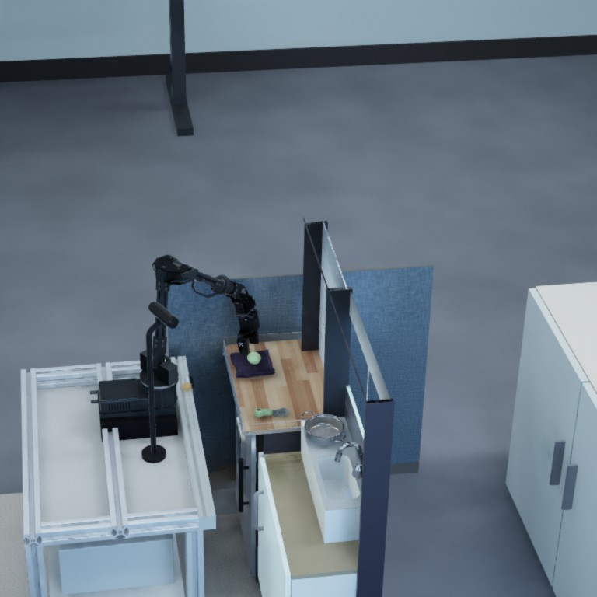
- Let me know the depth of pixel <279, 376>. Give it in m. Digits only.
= 3.81
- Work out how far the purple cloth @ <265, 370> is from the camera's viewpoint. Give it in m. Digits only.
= 3.81
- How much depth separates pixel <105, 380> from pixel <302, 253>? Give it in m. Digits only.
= 1.58
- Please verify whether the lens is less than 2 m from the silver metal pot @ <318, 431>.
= No.
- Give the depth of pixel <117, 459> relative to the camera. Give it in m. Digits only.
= 3.52
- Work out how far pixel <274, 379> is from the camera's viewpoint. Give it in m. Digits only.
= 3.80
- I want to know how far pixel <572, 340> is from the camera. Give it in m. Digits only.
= 3.64
